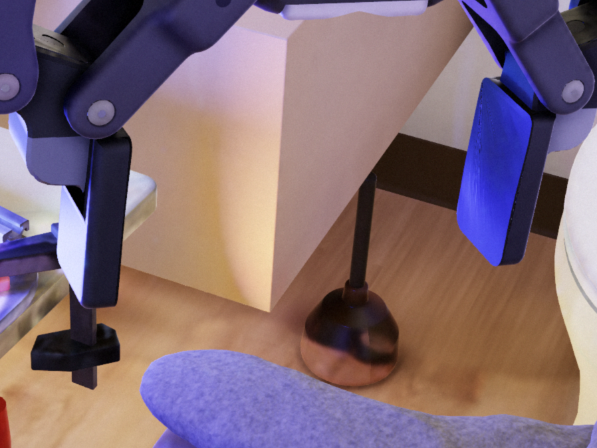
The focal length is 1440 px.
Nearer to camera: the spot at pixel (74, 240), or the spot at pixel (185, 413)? the spot at pixel (74, 240)
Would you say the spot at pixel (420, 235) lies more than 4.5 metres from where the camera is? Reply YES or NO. NO
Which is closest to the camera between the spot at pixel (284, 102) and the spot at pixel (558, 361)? the spot at pixel (284, 102)
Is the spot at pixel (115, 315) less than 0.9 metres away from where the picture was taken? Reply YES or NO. NO
